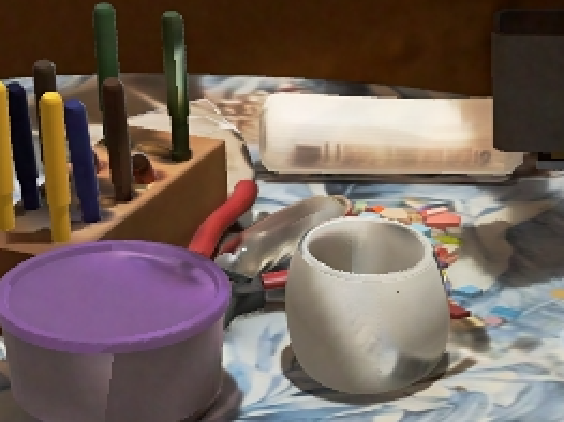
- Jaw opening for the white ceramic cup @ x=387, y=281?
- about 0.10 m
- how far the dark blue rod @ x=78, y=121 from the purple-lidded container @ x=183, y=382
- about 0.19 m
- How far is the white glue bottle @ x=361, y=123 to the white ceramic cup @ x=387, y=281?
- about 0.33 m
